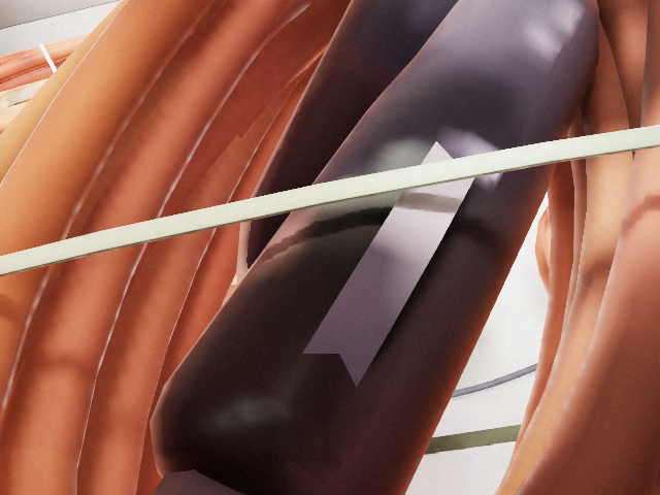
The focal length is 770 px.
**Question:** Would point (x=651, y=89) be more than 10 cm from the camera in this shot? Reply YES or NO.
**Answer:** NO.

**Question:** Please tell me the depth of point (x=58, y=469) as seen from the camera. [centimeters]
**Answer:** About 6.5 cm.

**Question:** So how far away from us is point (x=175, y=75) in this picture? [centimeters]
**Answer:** Maybe 9.2 cm.

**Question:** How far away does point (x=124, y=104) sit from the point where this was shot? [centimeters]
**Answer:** That's 8.1 cm.

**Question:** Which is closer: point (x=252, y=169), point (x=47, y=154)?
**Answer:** That would be point (x=47, y=154).

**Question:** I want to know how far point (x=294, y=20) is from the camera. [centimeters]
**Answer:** 11.5 cm from the camera.

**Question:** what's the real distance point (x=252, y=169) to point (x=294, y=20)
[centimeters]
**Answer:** Best guess: 2.4 cm.

